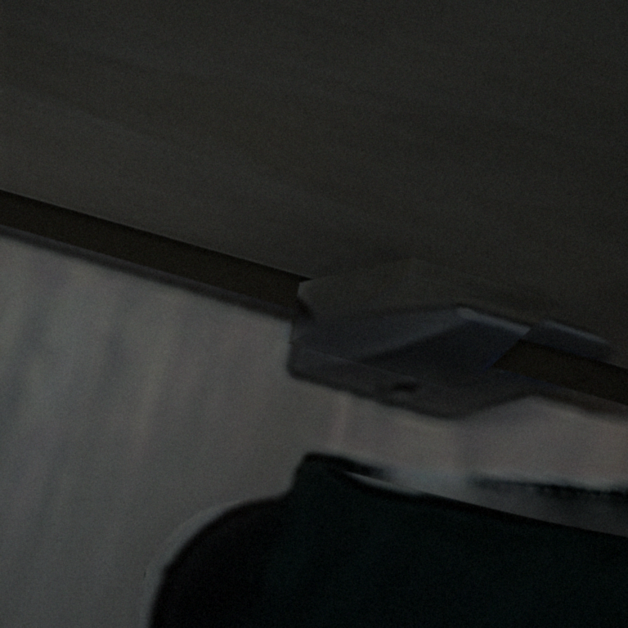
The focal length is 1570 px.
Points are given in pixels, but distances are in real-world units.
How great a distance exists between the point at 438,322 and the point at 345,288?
0.077 feet

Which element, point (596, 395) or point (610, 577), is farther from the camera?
point (596, 395)

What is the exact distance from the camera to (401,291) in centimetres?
35.5

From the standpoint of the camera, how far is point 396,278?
1.151 ft

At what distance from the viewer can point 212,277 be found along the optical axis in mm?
390

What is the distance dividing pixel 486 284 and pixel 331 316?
0.133 feet

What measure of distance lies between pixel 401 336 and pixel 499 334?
2.4 centimetres

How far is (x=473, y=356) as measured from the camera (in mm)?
384

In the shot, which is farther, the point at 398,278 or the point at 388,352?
the point at 388,352

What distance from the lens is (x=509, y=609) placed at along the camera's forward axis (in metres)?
0.351

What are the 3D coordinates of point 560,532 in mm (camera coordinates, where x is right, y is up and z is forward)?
(57, -50, 361)

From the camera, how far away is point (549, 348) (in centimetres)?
42.2

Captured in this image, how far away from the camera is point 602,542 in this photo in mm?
357

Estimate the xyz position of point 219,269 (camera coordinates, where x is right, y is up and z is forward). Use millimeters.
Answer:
(-24, 11, 391)

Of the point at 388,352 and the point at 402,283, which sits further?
the point at 388,352

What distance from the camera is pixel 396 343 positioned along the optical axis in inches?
15.03
